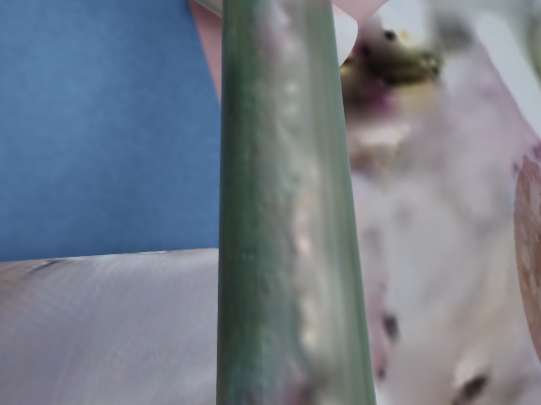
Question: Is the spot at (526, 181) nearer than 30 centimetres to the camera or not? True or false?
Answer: False.

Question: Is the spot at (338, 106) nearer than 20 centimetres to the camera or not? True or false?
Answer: True.

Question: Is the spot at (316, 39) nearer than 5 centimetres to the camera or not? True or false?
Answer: False.

